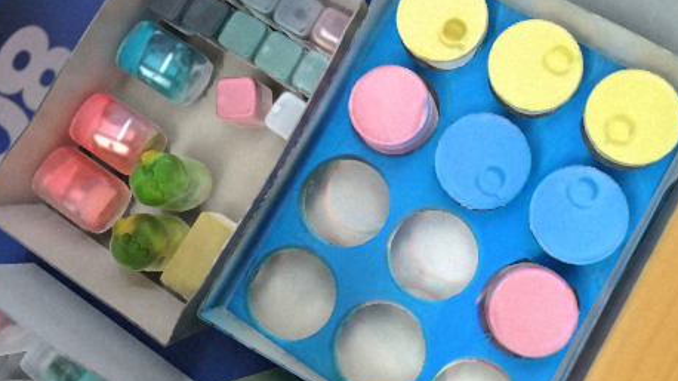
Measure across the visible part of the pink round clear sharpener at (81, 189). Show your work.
True span ≈ 3.3 cm
Opposite edges: (63, 214), (100, 164)
Span in the image = sqrt((100 - 63)^2 + (214 - 164)^2) = 62 px
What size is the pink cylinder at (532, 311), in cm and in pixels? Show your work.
True span ≈ 4.9 cm
Opposite edges: (491, 284), (572, 337)
Span in the image = sqrt((572 - 491)^2 + (337 - 284)^2) = 97 px
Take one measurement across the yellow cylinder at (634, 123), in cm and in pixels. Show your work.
True span ≈ 4.8 cm
Opposite edges: (634, 69), (634, 166)
Span in the image = 166 - 69 = 97 px
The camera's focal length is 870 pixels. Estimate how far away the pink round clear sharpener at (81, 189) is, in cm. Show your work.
Depth = focal length * true span / span in the image = 870 * 3.3 / 62 = 46.3 cm
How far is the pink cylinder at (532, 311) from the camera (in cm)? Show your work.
Depth = focal length * true span / span in the image = 870 * 4.9 / 97 = 43.9 cm
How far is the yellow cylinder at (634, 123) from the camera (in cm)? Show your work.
Depth = focal length * true span / span in the image = 870 * 4.8 / 97 = 43.1 cm
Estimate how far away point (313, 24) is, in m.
0.48
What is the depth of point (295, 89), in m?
0.50
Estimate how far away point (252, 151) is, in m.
0.51
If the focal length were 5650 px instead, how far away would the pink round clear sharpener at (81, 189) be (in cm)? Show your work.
Depth = focal length * true span / span in the image = 5650 * 3.3 / 62 = 300.7 cm
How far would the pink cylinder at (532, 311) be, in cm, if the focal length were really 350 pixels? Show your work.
Depth = focal length * true span / span in the image = 350 * 4.9 / 97 = 17.7 cm
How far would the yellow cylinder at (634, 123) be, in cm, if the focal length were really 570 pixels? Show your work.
Depth = focal length * true span / span in the image = 570 * 4.8 / 97 = 28.2 cm
